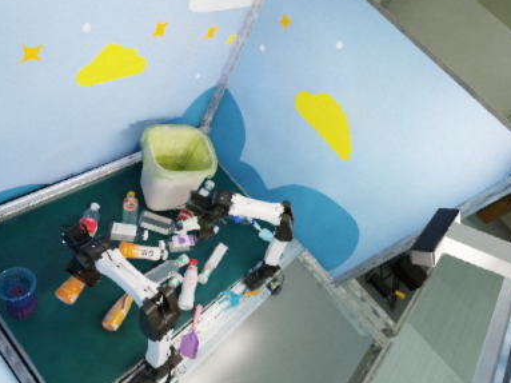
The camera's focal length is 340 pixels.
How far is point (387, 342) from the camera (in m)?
1.612
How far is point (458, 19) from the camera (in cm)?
192.5
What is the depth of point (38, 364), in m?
1.031
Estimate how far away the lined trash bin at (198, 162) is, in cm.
134.2
